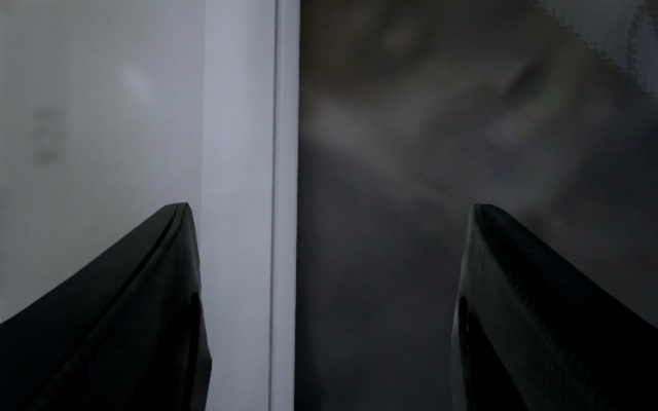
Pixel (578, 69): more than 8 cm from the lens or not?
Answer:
Yep.
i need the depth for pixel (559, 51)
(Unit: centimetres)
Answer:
Approximately 18.6 cm.
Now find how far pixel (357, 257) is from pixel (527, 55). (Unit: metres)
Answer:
Approximately 0.067 m.
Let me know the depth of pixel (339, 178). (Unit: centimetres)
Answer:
Approximately 17.4 cm.
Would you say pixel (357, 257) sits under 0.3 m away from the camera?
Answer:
Yep.
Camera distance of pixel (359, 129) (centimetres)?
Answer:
Approximately 17.5 cm.
